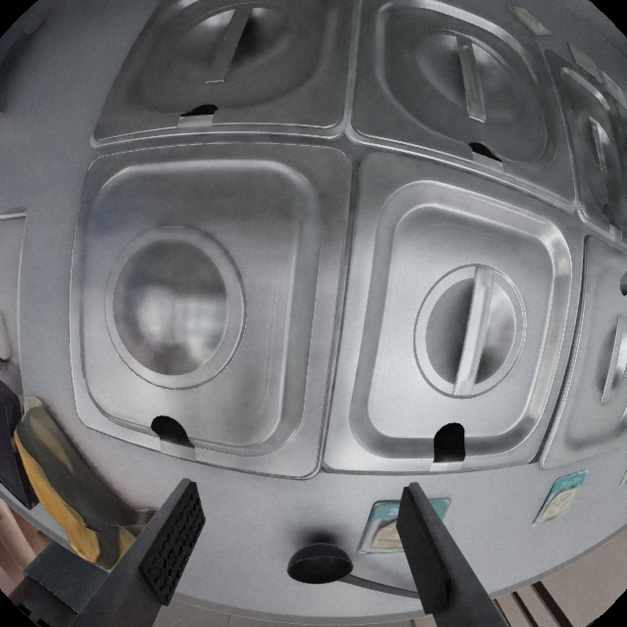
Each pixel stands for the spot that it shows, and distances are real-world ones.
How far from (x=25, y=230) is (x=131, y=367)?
5.86 inches

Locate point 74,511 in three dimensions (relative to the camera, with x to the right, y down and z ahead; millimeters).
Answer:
(-185, 154, 129)

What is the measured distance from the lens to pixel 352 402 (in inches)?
5.46

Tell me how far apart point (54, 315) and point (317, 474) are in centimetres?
19.2

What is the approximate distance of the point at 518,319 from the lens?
0.470ft

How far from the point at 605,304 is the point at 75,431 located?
40.0cm

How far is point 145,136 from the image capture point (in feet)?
0.40

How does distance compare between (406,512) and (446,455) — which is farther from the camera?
(446,455)

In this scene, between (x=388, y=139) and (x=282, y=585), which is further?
(x=282, y=585)

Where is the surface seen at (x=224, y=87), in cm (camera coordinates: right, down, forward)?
(-5.2, -13.2, 12.7)

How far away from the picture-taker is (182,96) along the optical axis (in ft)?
0.41

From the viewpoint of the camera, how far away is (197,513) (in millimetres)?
92

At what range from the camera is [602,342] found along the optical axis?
0.481ft

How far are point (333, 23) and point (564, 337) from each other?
0.819ft

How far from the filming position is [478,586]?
42 mm

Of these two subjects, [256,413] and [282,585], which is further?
[282,585]

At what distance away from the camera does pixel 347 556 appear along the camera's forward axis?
0.419 ft
